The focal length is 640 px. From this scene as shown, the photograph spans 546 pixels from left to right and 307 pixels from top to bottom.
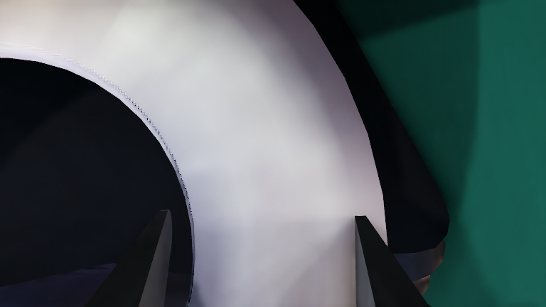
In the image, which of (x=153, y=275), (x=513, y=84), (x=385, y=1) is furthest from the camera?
(x=385, y=1)

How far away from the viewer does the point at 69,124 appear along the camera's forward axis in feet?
0.551

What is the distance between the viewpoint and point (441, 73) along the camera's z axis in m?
0.163

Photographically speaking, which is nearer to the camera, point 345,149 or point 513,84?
point 345,149

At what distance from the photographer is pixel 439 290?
17.9cm

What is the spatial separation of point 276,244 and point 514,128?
0.064 m

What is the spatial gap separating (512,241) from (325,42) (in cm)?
8.8

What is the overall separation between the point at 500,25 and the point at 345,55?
67mm

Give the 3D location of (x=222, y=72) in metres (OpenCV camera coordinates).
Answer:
(-0.009, -0.014, 0.110)

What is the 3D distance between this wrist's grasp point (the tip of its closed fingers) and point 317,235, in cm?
1.2

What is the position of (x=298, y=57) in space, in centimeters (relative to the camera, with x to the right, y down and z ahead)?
(0.5, -1.7, 11.2)

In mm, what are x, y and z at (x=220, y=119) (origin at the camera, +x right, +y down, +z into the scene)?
(-9, -6, 109)

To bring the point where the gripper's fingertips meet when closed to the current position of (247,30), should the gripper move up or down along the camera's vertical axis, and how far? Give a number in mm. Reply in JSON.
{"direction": "up", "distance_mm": 33}

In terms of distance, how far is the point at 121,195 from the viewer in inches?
6.08

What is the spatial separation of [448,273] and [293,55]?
9.0cm

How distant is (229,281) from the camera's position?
0.105 meters

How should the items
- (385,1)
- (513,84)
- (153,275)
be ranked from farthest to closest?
(385,1) → (513,84) → (153,275)

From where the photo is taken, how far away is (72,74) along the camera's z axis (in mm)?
181

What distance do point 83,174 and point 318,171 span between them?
72 millimetres

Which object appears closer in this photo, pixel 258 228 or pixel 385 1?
pixel 258 228

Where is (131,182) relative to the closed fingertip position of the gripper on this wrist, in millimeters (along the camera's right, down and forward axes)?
(-32, -4, 42)

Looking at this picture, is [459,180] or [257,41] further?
[459,180]

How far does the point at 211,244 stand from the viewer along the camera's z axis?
0.345 ft

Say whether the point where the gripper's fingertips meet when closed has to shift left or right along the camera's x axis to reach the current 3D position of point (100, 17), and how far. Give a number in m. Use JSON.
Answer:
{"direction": "left", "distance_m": 0.027}

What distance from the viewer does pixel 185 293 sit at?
5.81 inches

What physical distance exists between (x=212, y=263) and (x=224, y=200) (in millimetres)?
10

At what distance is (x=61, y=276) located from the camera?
0.460 feet
